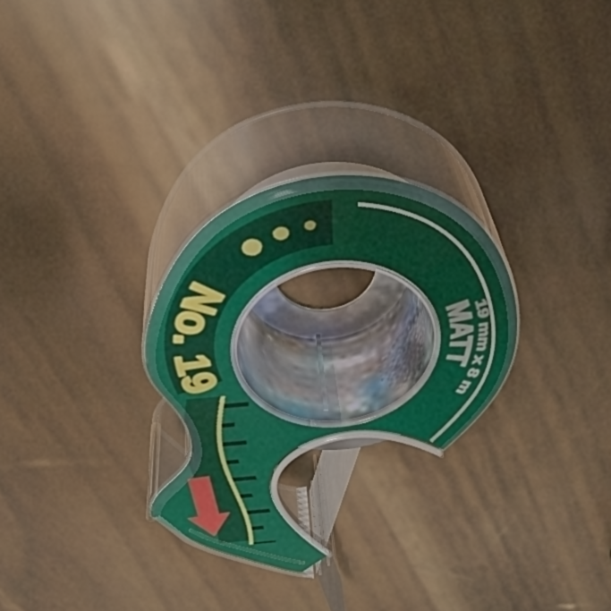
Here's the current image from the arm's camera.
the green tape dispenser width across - 55 millimetres
